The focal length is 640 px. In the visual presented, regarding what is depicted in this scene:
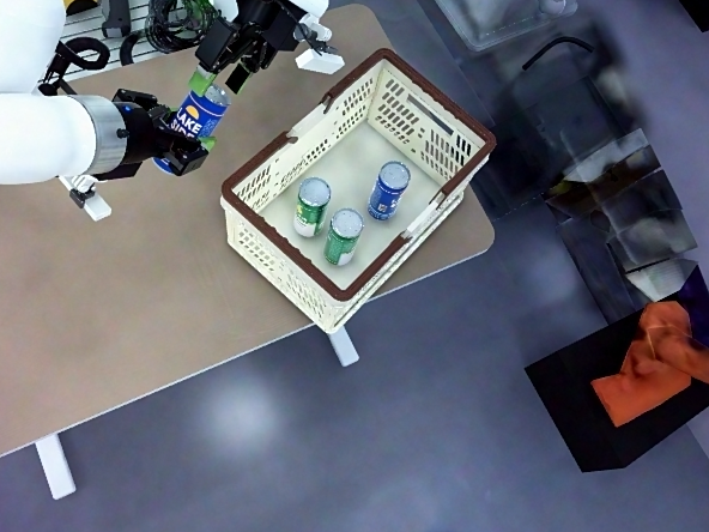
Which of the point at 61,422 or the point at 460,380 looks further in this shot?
the point at 460,380

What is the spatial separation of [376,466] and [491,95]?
56.56 inches

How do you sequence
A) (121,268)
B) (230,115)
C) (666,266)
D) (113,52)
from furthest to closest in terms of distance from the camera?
(666,266), (113,52), (230,115), (121,268)

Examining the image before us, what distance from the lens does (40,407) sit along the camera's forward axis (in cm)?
98.8

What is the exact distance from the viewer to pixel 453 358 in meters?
2.047

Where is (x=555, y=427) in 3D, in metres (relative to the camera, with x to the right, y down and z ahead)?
(0.635, 0.510, 2.018)

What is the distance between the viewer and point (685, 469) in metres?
2.034

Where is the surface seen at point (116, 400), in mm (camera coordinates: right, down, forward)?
(-372, 211, 1008)

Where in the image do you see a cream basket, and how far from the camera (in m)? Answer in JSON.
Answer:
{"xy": [363, 273], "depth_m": 0.920}

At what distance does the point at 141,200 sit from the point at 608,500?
165.3 centimetres

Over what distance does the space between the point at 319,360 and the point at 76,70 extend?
1.057 m

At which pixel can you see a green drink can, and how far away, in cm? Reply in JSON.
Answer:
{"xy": [315, 213], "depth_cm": 105.0}

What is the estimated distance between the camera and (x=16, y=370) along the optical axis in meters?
1.002

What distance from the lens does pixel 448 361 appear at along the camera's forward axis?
80.39 inches

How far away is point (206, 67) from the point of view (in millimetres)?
791

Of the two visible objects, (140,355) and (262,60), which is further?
(140,355)

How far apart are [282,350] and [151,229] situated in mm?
928

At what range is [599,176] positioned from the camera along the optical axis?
90.24 inches

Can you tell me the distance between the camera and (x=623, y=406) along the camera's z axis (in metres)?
1.719

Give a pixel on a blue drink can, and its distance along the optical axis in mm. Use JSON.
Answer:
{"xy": [381, 207], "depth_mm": 1126}
